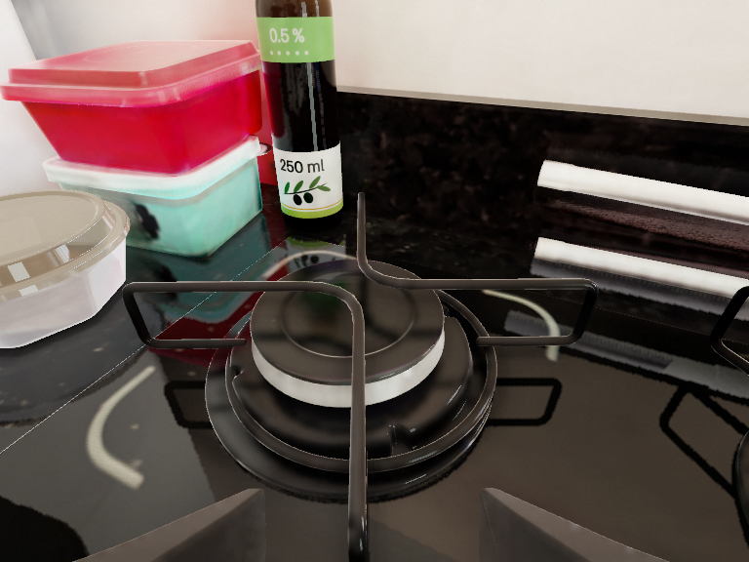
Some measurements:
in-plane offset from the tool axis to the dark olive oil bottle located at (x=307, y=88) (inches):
left 1.8; up 6.2
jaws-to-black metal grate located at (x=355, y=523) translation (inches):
left 0.2; down 0.7; forward 0.9
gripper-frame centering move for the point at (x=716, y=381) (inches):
right 6.7; down 0.6
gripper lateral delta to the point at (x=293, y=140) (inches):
left 2.3
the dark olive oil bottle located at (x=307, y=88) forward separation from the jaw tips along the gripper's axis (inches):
8.6
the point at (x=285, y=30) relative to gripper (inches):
left 2.2; up 7.3; forward 7.9
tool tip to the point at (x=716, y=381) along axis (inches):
5.0
